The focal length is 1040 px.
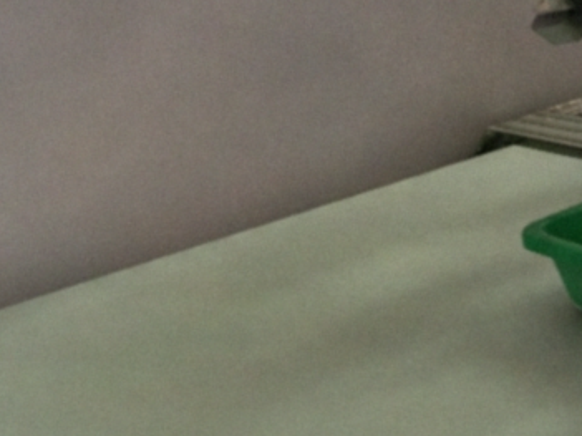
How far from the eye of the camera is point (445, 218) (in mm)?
1041

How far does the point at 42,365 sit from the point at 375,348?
291mm

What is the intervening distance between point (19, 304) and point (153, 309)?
16.7 centimetres

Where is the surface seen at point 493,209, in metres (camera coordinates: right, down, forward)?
(0.199, -0.008, 1.038)

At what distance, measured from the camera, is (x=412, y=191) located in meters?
1.142

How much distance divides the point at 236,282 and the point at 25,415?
0.257m

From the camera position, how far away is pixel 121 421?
75.5 centimetres

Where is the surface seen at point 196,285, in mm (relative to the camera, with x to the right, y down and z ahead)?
(-90, 65, 991)

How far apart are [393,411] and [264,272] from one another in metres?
0.317

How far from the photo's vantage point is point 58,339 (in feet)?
3.047

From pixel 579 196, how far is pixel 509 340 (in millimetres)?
309

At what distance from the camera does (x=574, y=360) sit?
72.0cm

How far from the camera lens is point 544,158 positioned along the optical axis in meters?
1.164

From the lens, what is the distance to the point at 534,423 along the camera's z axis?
653mm

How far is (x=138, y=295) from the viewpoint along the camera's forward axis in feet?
3.264

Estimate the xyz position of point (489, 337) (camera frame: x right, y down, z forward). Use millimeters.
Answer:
(147, 89, 776)

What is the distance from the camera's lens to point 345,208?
1.130 meters

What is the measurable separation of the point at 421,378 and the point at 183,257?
404mm
